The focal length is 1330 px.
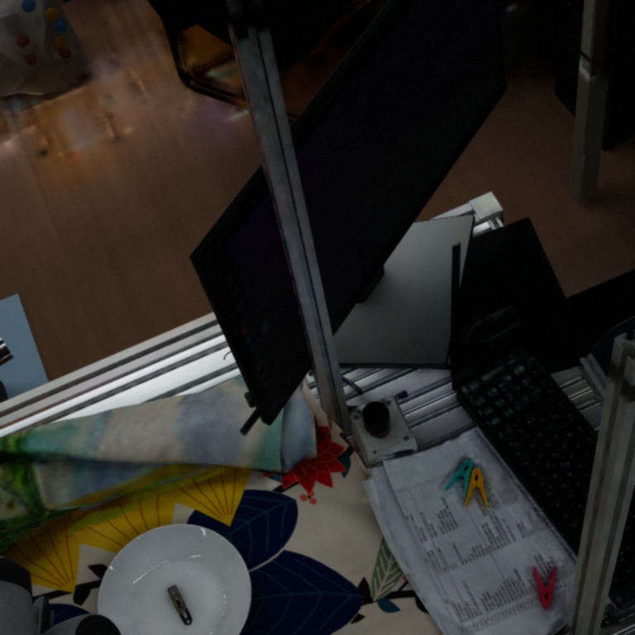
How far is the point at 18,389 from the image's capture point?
2.804 metres

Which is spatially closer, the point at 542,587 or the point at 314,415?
the point at 542,587

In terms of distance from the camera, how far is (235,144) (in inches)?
121.14

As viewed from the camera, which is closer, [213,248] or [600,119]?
[213,248]

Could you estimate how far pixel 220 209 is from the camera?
2.987 metres

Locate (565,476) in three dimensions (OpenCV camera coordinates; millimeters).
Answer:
(330, 211, 1761)

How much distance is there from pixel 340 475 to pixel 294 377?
202 millimetres

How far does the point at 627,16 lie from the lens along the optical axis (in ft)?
8.495

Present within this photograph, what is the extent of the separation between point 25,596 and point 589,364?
83.6cm

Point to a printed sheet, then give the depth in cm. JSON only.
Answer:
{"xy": [512, 536], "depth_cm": 174.0}

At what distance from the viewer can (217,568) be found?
5.770ft

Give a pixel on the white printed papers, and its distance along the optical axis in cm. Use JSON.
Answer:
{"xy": [375, 494], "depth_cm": 175.5}

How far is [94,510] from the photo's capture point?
1833mm

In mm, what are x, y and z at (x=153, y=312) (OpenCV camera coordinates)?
(-355, -12, 2869)

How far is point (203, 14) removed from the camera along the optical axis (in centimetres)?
267.3

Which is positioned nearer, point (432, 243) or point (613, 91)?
point (432, 243)

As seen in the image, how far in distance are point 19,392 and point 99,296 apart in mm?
275

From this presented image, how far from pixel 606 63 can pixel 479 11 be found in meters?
0.860

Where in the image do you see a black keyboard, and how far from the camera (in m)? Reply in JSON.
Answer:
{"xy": [546, 470], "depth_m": 1.765}

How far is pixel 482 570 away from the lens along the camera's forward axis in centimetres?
172.1
